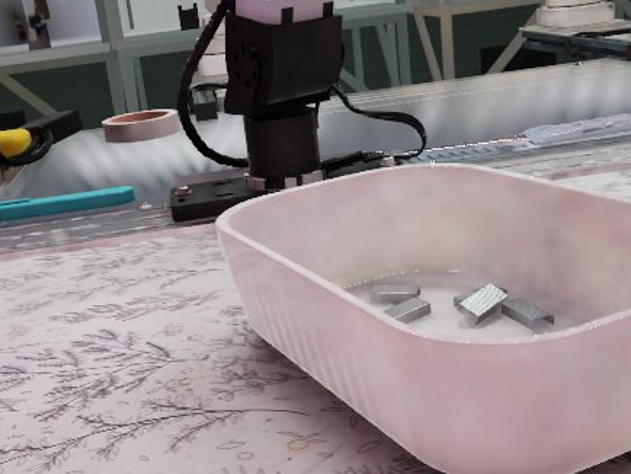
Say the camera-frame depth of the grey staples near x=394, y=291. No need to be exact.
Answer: 48 centimetres
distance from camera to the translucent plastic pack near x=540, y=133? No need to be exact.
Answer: 81 centimetres
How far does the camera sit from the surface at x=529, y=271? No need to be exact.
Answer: 46 centimetres
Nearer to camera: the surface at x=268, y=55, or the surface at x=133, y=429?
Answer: The surface at x=133, y=429
